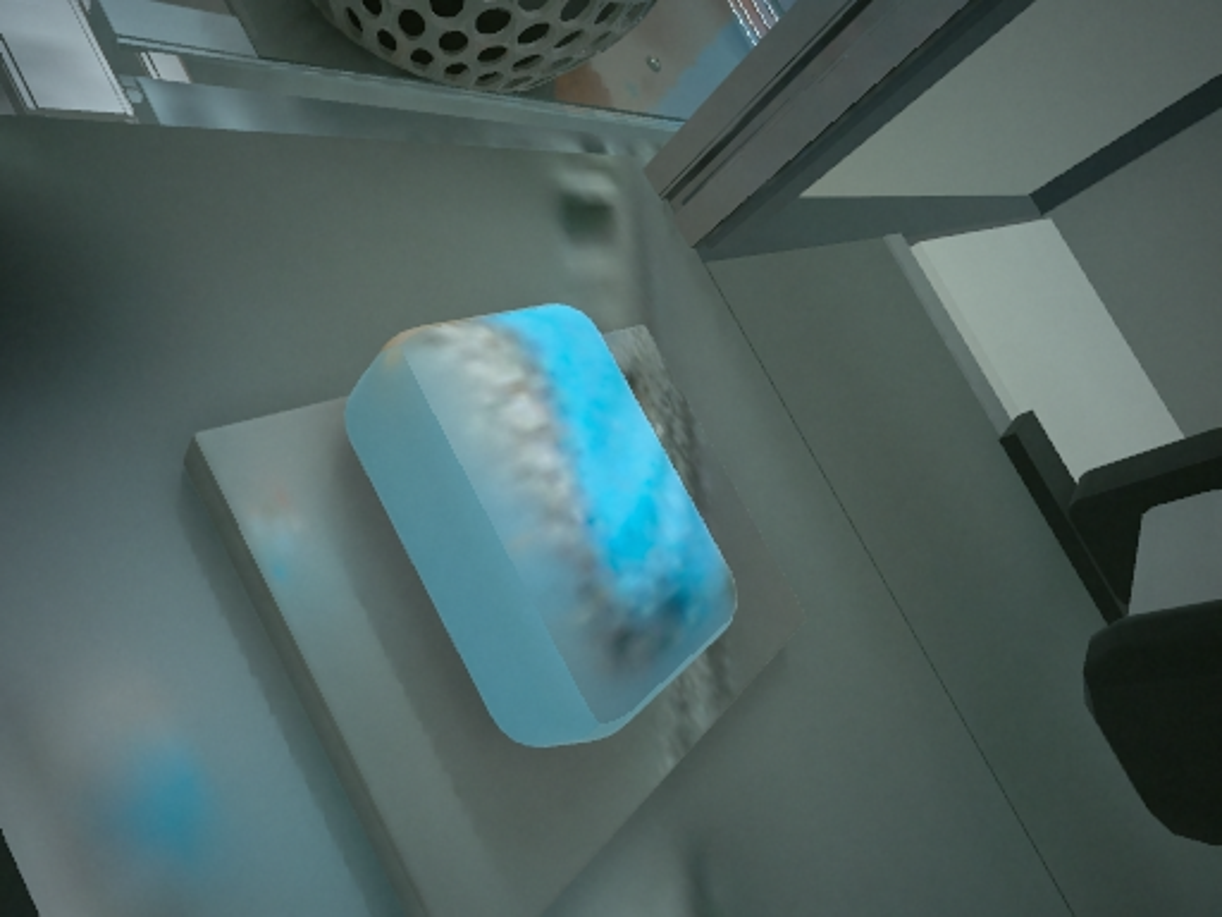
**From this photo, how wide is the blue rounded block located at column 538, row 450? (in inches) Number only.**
2.4

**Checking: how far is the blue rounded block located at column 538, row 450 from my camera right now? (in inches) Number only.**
5.0

